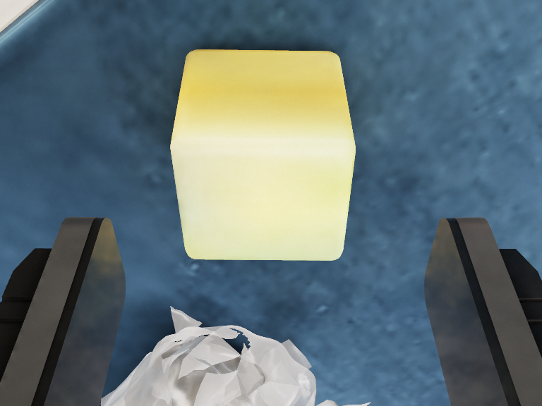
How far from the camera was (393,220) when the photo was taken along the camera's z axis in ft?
0.579

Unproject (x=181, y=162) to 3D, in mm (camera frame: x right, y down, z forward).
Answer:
(-17, -8, 115)

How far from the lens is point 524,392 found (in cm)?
7.6

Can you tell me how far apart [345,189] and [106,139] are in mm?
71

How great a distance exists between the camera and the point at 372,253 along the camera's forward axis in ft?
0.611

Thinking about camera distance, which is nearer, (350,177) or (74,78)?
(350,177)

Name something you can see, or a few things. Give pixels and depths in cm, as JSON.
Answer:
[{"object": "yellow cube", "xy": [246, 189], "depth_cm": 11.9}]

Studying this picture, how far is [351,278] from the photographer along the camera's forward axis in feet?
0.638

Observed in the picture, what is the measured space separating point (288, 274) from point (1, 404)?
4.91 inches

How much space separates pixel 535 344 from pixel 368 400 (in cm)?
17.7

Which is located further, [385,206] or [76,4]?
[385,206]

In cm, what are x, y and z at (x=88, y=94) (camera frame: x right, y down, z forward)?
(-4.5, -2.7, 14.8)

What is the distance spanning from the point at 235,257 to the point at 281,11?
0.184 feet

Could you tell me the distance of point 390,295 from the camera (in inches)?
7.89

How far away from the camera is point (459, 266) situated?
0.308 ft

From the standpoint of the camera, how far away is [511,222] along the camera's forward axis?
0.579 feet

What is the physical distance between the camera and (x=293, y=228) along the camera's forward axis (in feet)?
0.418

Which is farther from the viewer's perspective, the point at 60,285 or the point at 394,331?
the point at 394,331
